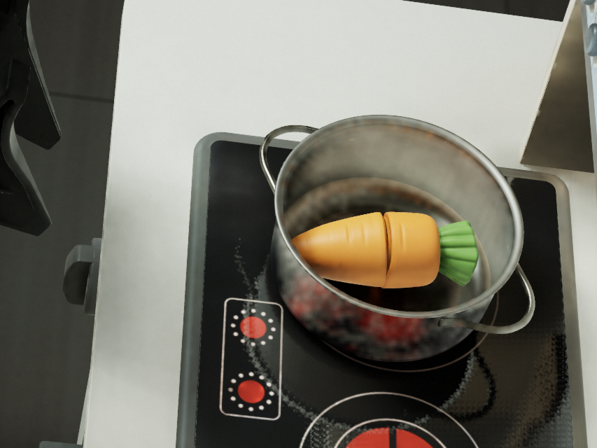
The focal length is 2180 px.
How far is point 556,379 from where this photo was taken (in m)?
1.06

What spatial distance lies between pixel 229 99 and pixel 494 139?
14.2 centimetres

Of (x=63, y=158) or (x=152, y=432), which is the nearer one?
(x=152, y=432)

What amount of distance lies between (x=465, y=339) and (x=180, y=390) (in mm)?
145

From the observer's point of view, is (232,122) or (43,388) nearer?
(232,122)

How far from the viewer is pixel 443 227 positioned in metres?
1.06

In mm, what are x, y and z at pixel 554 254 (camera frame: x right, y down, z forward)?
(130, 15, 1109)

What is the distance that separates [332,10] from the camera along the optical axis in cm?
119.1

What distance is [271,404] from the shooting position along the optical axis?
1.02 meters

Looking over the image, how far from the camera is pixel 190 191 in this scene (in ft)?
3.60

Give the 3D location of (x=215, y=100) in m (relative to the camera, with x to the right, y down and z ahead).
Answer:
(-0.043, -0.064, 1.137)

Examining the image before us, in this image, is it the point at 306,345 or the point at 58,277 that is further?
the point at 58,277

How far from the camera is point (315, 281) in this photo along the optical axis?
101.6 cm

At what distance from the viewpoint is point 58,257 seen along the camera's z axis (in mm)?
1745

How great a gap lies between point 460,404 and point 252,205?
14.8cm

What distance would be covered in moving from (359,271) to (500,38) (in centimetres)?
21.2

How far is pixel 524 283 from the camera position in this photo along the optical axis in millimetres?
1041
